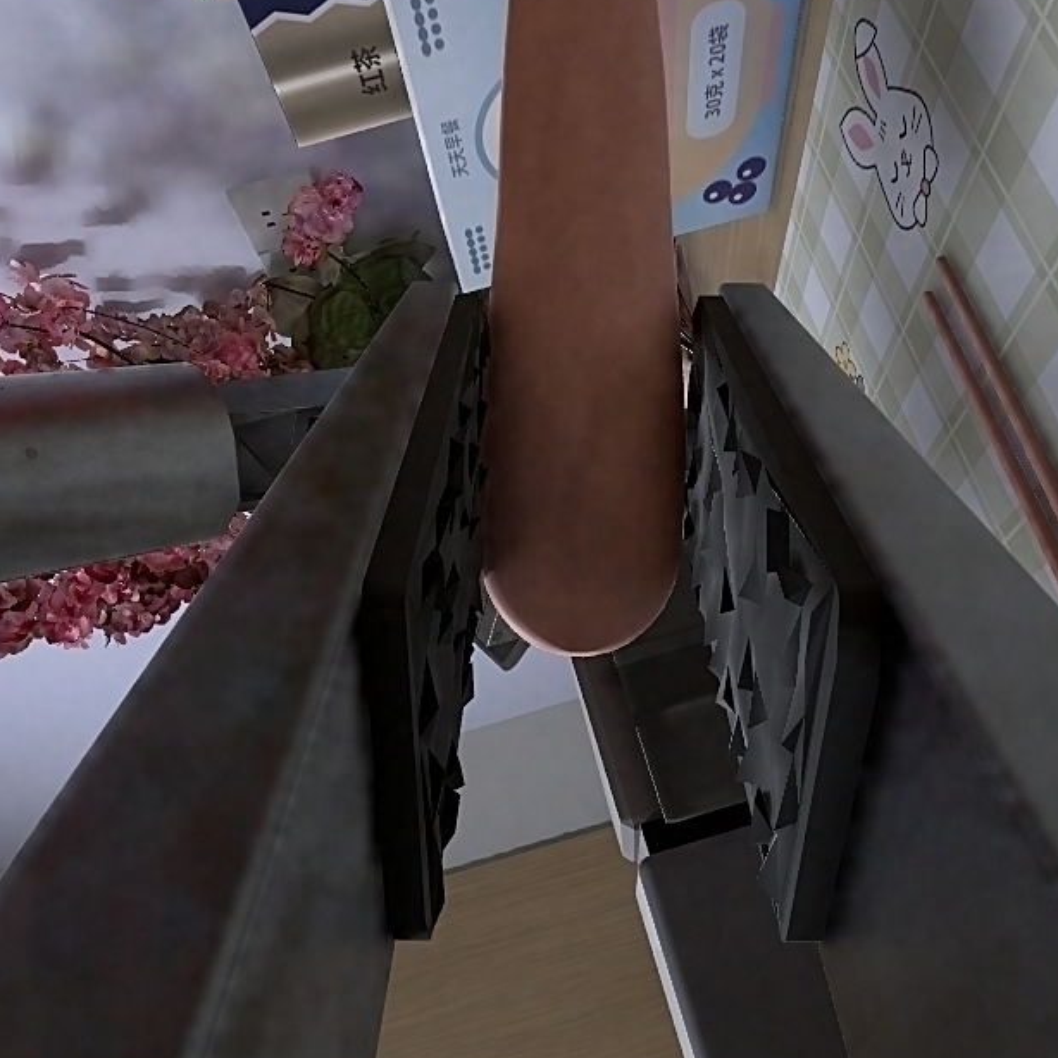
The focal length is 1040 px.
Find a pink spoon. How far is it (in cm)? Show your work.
Pixel: (603, 553)
Edge pixels: (491, 273), (675, 273)
Span in the image = 675 - 491 = 184 px
Physical span ≈ 1.6 cm
Depth = focal length * physical span / span in the image = 1040 * 1.6 / 184 = 9.0 cm
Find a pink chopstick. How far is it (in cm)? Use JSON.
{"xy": [1005, 450], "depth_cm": 46.2}
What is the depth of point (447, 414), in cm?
6.4
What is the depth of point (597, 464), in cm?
8.8
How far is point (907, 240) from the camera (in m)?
0.508
